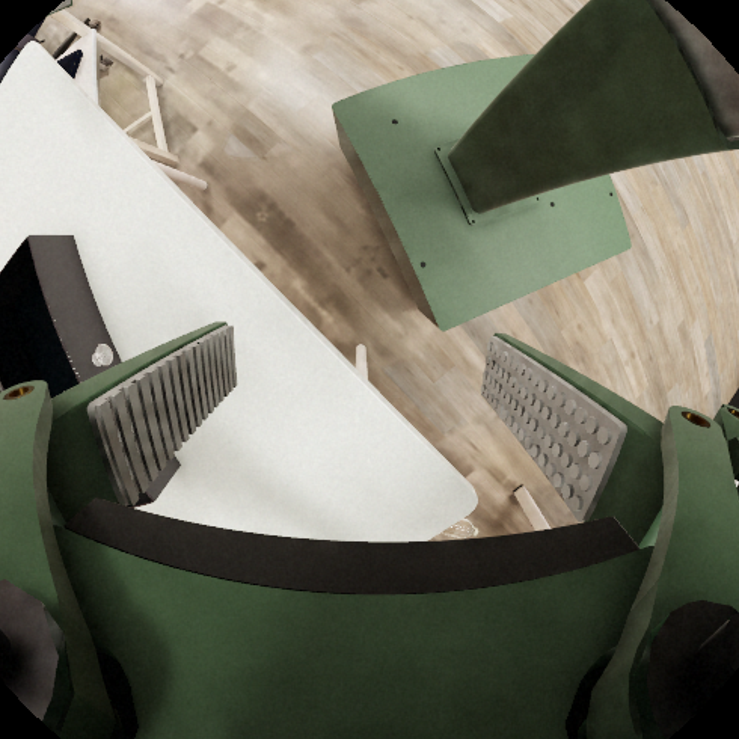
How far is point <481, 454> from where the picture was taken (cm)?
It's 115.4 centimetres away.
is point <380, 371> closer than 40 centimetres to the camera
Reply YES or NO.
NO.
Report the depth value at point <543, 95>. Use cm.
I'd estimate 21.7 centimetres.
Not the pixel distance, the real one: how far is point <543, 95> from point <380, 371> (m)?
It comes to 0.883 metres.
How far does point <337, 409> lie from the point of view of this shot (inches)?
I'd estimate 9.7 inches.
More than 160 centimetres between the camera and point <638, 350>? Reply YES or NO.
NO.
